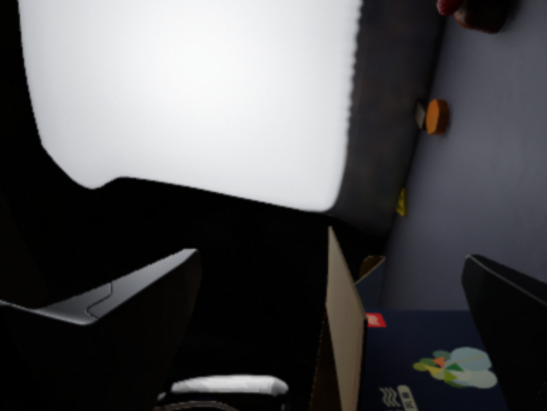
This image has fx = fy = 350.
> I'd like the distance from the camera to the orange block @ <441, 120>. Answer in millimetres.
411 millimetres
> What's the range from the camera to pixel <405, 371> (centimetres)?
17.1 centimetres
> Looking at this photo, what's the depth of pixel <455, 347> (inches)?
7.5 inches
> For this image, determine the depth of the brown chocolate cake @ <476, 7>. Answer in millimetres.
255 millimetres
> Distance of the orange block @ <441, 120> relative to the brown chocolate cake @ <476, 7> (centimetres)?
17.7 centimetres
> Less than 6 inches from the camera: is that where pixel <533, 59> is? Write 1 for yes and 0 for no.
0
